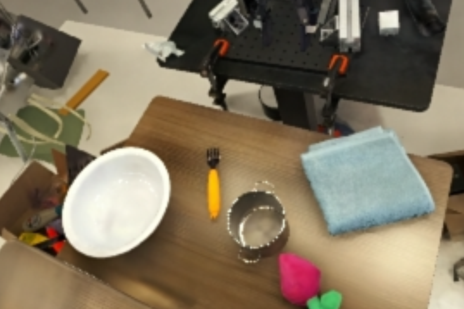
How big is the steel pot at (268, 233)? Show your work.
Physical size: about 11.1 cm
Opposite edges: (243, 193), (274, 255)
Apparent size = sqrt((274 - 243)^2 + (255 - 193)^2) = 69 px
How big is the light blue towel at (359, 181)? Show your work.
Physical size: about 17.0 cm
Opposite edges: (314, 195), (413, 166)
Apparent size = sqrt((413 - 314)^2 + (195 - 166)^2) = 103 px
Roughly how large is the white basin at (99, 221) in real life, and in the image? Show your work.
Physical size: about 21.0 cm
Opposite edges: (72, 246), (160, 159)
Apparent size = sqrt((160 - 72)^2 + (246 - 159)^2) = 124 px
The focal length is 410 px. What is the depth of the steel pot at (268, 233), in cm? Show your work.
Distance from the camera = focal length * physical size / apparent size = 410 * 11.1 / 69 = 66.0 cm
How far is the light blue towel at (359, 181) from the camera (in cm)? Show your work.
Distance from the camera = focal length * physical size / apparent size = 410 * 17.0 / 103 = 67.7 cm
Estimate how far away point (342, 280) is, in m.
0.63
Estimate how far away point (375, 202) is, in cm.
65.0
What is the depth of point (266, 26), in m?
0.54
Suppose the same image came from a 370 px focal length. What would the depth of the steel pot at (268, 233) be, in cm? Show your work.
Distance from the camera = focal length * physical size / apparent size = 370 * 11.1 / 69 = 59.5 cm
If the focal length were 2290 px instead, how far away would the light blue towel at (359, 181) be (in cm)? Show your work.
Distance from the camera = focal length * physical size / apparent size = 2290 * 17.0 / 103 = 378.0 cm
